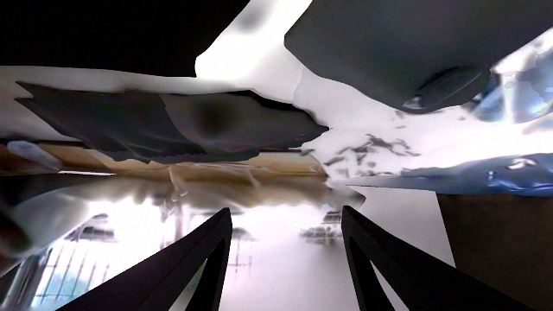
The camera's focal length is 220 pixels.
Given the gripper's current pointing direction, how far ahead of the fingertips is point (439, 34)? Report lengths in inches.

About 11.6 inches along the axis.

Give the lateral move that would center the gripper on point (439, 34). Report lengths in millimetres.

Roughly 229 millimetres right.

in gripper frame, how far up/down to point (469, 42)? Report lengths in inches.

It's 3.2 inches up in the gripper's frame.

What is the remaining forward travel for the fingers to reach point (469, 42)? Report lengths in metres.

0.316 metres ahead.

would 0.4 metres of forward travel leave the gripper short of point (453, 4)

Nope.

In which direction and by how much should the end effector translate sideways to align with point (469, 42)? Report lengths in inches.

Estimate: 11.5 inches right.

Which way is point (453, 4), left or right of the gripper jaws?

Right!

